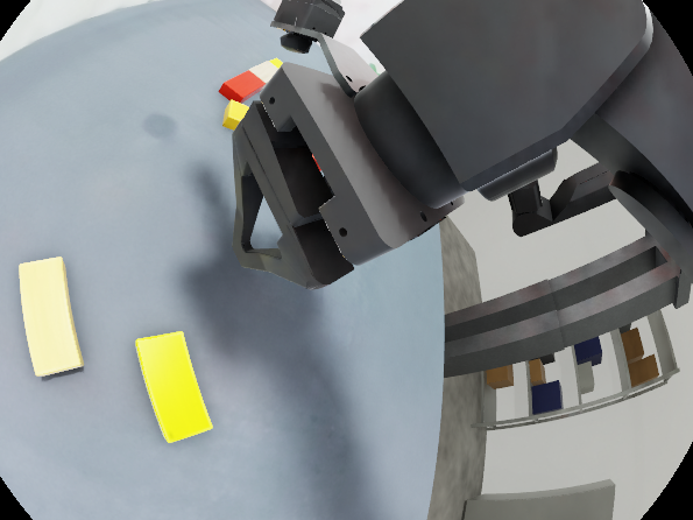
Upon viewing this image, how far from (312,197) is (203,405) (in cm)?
13.3

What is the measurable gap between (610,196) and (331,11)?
27.73 inches

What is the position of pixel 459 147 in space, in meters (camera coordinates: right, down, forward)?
(0.027, -0.027, 0.059)

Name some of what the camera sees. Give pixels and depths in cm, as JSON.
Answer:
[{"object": "pale yellow block", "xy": [59, 356], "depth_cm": 7.9}, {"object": "red rectangular block", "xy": [246, 81], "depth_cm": 25.9}, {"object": "bright yellow block", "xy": [172, 379], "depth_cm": 12.3}]

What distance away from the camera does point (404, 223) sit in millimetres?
77

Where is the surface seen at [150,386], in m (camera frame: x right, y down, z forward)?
(-0.105, 0.069, 0.112)

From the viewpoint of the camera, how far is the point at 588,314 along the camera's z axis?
0.354m

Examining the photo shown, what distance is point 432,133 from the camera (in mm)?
62

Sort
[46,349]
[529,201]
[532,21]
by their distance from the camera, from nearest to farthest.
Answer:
1. [532,21]
2. [46,349]
3. [529,201]

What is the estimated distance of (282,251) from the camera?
94 mm

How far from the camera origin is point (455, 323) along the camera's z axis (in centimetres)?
60.4

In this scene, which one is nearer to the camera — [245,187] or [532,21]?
[532,21]

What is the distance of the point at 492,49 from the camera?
45mm

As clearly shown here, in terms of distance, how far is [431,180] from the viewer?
0.082 metres

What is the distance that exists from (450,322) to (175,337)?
0.609 m

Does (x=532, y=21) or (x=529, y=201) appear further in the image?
(x=529, y=201)

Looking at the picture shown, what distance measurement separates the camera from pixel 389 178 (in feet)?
0.265
